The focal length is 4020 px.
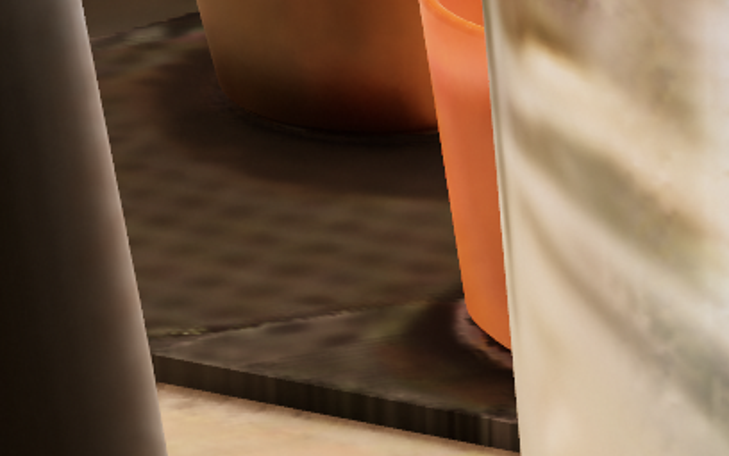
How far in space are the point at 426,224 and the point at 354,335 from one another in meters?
0.041

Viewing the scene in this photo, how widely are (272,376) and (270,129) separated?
0.308 ft

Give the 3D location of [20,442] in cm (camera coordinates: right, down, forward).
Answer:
(-2.9, 1.8, 34.2)

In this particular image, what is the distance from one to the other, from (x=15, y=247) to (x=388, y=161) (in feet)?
0.883

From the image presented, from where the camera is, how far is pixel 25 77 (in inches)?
13.41

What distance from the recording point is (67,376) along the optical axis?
1.140ft

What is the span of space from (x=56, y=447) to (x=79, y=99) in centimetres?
3.1

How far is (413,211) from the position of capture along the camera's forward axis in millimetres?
587

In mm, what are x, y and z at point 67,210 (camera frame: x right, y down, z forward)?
(-26, -2, 347)

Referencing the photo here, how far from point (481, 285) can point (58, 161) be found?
0.642ft

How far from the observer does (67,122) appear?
34.8cm

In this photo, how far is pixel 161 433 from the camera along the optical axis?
37.4 centimetres

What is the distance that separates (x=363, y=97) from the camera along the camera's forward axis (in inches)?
24.02

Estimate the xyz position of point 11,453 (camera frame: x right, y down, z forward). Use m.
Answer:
(-0.030, 0.019, 0.341)

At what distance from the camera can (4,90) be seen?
33.7 centimetres

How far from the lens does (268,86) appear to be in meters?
0.616

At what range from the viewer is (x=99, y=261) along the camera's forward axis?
13.94 inches

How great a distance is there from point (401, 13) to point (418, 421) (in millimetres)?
96
